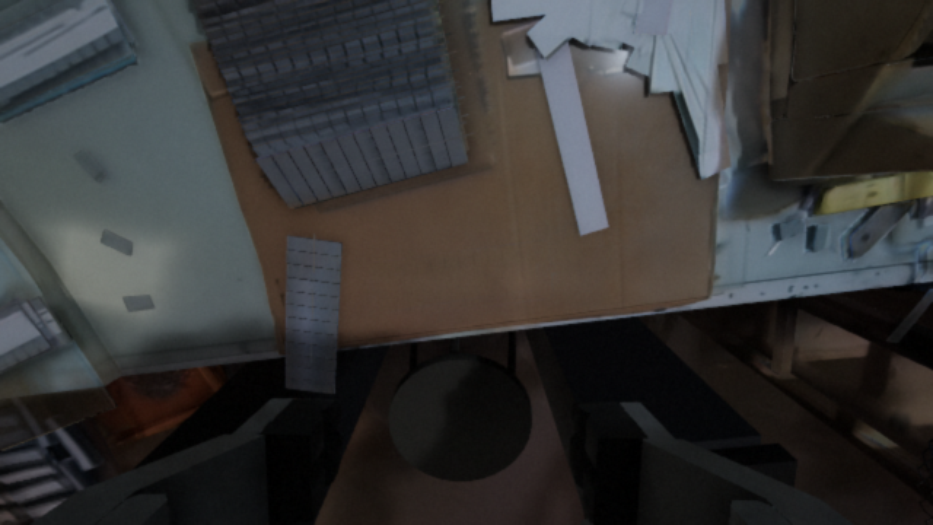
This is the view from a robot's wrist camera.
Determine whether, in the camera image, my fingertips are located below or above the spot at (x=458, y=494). above
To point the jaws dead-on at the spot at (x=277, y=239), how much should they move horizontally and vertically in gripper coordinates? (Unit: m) left: 0.136 meters; up: 0.035 meters
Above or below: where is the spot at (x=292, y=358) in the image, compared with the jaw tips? above
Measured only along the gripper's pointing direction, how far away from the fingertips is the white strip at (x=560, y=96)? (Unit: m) about 0.172 meters
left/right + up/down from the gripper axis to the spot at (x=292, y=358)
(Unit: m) left: 0.136 meters; down: 0.060 meters
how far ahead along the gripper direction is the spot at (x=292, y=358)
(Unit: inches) about 8.0 inches
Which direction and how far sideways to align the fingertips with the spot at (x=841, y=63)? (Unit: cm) right: 20.7 centimeters
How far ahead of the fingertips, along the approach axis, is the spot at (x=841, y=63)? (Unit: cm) about 13.1 centimeters
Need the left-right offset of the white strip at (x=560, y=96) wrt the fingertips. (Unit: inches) right: 2.5 inches
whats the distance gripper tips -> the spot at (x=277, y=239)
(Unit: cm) about 23.7 centimeters
